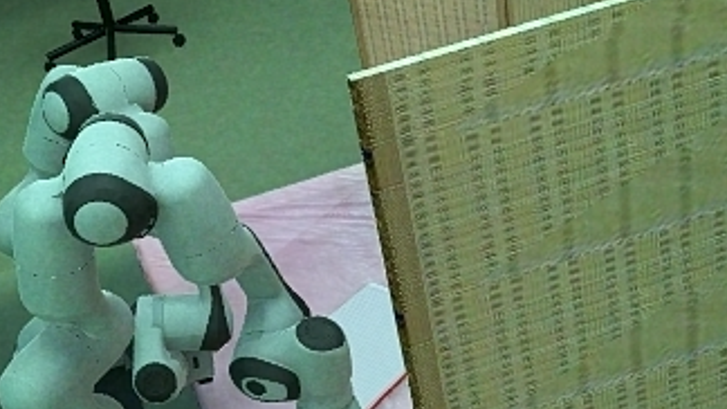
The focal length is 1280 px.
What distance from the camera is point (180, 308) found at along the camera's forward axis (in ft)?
6.925

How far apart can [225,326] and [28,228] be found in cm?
52.8

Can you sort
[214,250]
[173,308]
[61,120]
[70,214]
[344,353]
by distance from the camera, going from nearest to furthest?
[70,214] → [214,250] → [344,353] → [61,120] → [173,308]

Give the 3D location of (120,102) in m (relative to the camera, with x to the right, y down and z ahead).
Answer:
(-0.385, -0.162, 2.006)

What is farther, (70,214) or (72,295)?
(72,295)

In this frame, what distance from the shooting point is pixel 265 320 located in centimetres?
189.2

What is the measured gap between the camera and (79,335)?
5.977 feet

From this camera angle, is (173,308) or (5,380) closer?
(5,380)

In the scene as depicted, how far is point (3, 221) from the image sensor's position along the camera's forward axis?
2.167m

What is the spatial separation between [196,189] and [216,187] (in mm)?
40

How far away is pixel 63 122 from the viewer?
1.970 meters

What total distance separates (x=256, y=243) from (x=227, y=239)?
0.129 meters

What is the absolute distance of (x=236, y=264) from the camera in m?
1.737

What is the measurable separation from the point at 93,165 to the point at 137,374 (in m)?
0.563

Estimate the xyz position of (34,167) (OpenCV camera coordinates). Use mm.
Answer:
(-563, -64, 2163)

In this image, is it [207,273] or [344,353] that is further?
[344,353]

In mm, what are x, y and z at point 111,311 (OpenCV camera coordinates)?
(-366, 155, 1838)

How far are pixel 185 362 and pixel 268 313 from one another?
0.355m

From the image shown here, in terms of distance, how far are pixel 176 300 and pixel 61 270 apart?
441 mm

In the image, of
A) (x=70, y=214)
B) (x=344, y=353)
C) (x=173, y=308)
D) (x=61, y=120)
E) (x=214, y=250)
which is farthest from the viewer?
(x=173, y=308)

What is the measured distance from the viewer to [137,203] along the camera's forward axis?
160.6cm

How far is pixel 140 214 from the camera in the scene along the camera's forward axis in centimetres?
161.1

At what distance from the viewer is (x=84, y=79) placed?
198.5 centimetres
